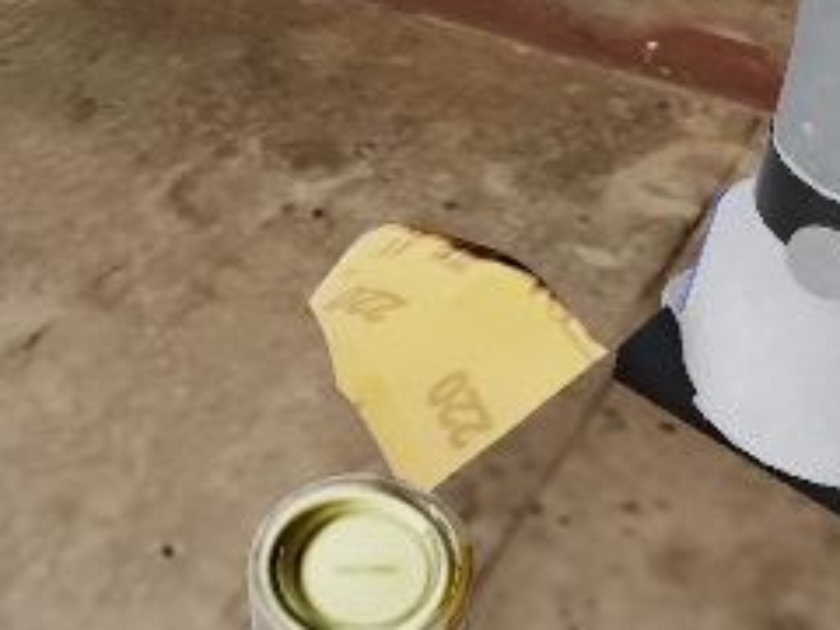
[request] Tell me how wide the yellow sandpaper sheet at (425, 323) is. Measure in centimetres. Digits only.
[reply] 11
